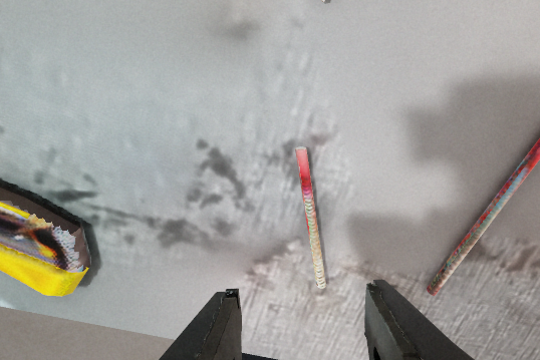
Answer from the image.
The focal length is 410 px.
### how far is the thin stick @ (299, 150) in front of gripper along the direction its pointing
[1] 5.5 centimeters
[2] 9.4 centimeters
2

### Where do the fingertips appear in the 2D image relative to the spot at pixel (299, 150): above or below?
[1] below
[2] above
1

